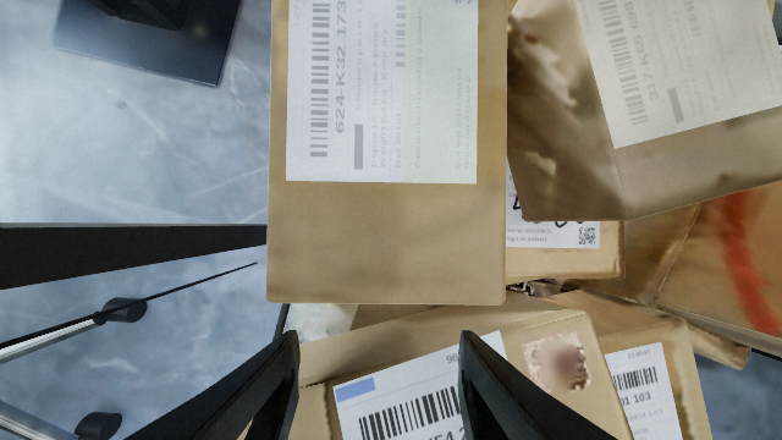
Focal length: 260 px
Operator: How far should you strafe to line up with the surface at (x=716, y=119), in inches? Roughly is fine. Tell me briefly.
Robot: Close to 6 inches to the right.
Operator: Distance from the end of the fingers to the brown parcel near (x=346, y=191), please. In inches, please. Roughly is fine. Tell me briefly.
Robot: The gap is 2 inches.
Operator: Lining up with the surface at (x=414, y=141) — what's the left/right and up/down move for the gripper, in inches? Roughly is fine. Tell me briefly.
Robot: 1 inch to the right and 3 inches up should do it.
